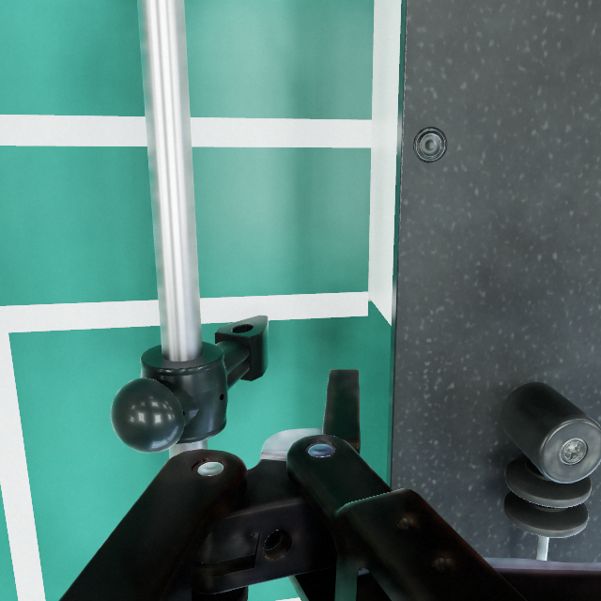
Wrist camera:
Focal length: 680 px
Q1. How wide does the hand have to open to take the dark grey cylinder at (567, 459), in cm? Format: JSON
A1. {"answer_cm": 2.5}

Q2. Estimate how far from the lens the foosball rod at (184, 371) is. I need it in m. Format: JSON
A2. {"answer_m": 0.258}

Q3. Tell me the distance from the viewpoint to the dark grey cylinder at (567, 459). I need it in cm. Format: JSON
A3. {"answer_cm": 23.8}

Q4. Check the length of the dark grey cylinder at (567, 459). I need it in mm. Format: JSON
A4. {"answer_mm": 41}

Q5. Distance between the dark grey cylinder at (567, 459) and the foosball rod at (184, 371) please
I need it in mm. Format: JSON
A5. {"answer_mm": 145}

